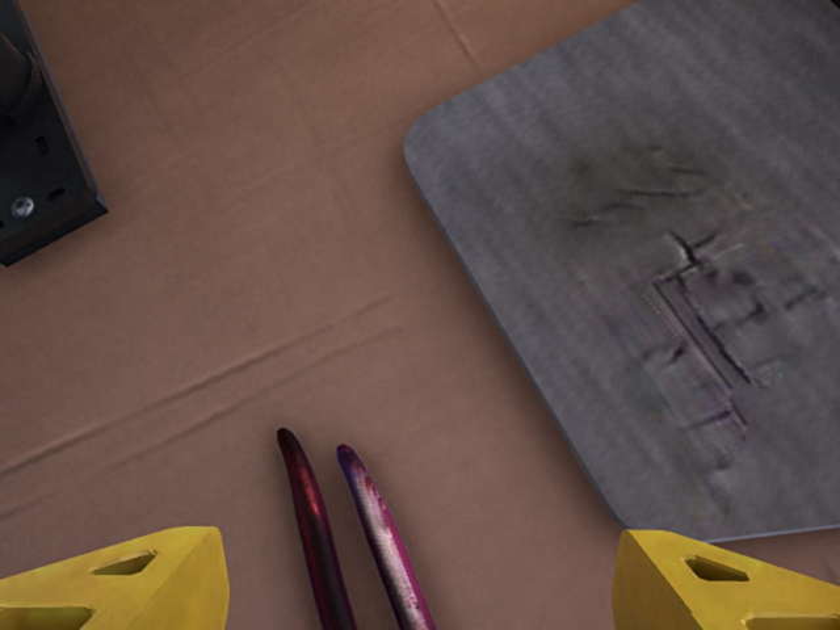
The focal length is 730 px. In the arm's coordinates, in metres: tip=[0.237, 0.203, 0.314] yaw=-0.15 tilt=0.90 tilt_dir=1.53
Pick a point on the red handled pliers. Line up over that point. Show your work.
Red handled pliers: at (331, 584)
Spot straight below the gripper: (505, 607)
Error right in the image ≈ -0.068 m
Error up in the image ≈ 0.009 m
Image right, in the arm's axes = (cos(yaw), sin(yaw)) = (cos(-0.15), sin(-0.15)) = (0.989, -0.149)
Image up, in the arm's axes = (-sin(yaw), cos(yaw)) = (0.149, 0.989)
Move = error right × image right + error up × image up = -0.068 × (0.989, -0.149) + 0.009 × (0.149, 0.989) = (-0.066, 0.019) m
Goal = tip + move = (0.237, 0.203) + (-0.066, 0.019) = (0.171, 0.222) m
Length of the move = √((-0.066)² + 0.019²) = 0.069 m
Lined up to begin with (within 0.02 m)? 0.069 ≥ 0.02, so no
